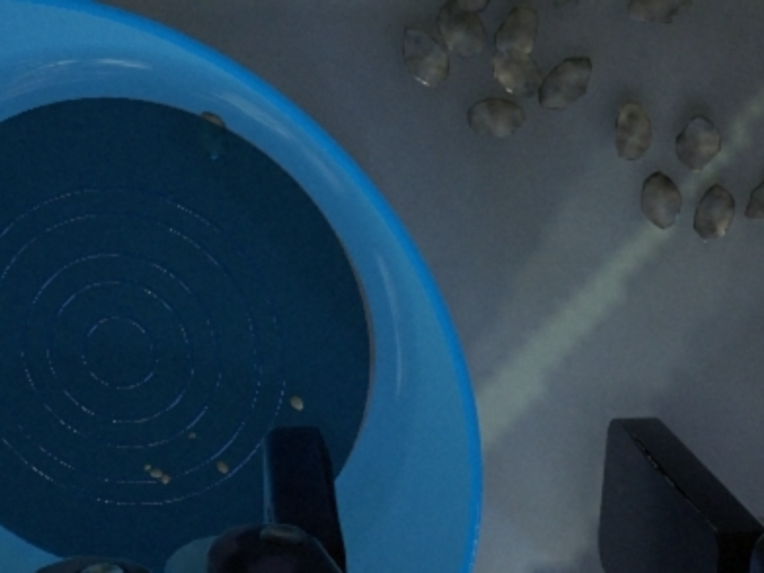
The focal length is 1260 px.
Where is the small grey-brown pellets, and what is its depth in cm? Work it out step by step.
Pixel: (522, 79)
Endpoints: (498, 29), (577, 99)
Apparent span = √((577 − 498)² + (99 − 29)²) = 106 px
Real span ≈ 1.5 cm
Distance = focal length × real span / apparent span = 1260 × 1.5 / 106 = 17.8 cm
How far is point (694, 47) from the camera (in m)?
0.174
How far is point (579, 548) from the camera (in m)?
0.201
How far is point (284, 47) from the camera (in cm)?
18.5
